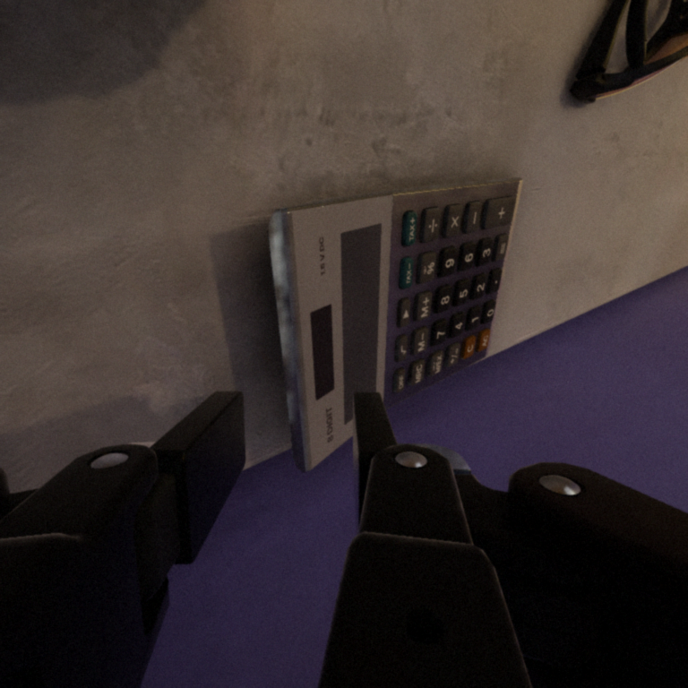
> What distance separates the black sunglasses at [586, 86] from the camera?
Its depth is about 17.6 centimetres.
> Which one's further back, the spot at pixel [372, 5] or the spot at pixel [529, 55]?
It's the spot at pixel [529, 55].
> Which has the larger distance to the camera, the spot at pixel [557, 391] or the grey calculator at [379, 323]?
It would be the spot at pixel [557, 391].
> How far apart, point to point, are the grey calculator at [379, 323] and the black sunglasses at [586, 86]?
About 15.8 centimetres, straight-line.
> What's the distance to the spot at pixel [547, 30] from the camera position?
16.1 centimetres.
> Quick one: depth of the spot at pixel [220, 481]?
I'd say 7.9 centimetres.
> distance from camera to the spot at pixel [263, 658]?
Maybe 12.1 centimetres.
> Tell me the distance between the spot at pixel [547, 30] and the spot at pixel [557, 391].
Roughly 19.5 centimetres in a straight line.
